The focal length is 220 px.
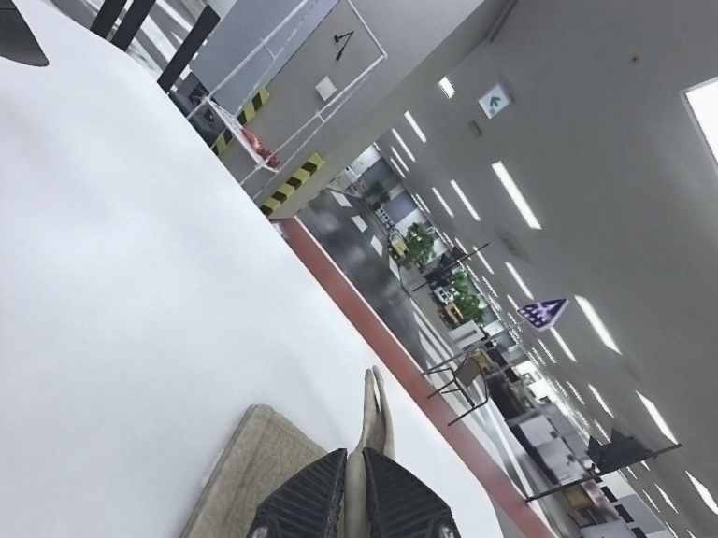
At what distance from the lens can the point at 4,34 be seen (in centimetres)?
11.5

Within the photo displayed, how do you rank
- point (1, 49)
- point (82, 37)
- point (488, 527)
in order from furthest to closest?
point (488, 527), point (82, 37), point (1, 49)

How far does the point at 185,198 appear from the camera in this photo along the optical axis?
0.31 meters

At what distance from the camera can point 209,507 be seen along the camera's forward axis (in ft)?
0.46

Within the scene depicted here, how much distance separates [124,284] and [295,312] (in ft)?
0.65

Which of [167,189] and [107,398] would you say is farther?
[167,189]

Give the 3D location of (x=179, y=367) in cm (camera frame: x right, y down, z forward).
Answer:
(-14.7, 8.1, 18.5)

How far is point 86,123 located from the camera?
9.92 inches

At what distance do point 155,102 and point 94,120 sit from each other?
0.579ft

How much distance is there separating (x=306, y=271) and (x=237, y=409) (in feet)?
0.95

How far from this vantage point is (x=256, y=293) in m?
0.31

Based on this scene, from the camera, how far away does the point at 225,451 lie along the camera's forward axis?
0.17m

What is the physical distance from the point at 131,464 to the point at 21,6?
0.55 meters

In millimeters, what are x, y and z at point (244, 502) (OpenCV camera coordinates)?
(-81, 165, 158)

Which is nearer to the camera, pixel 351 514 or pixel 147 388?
pixel 351 514

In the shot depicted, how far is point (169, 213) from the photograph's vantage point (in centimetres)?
27.0

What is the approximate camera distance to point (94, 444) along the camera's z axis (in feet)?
0.42
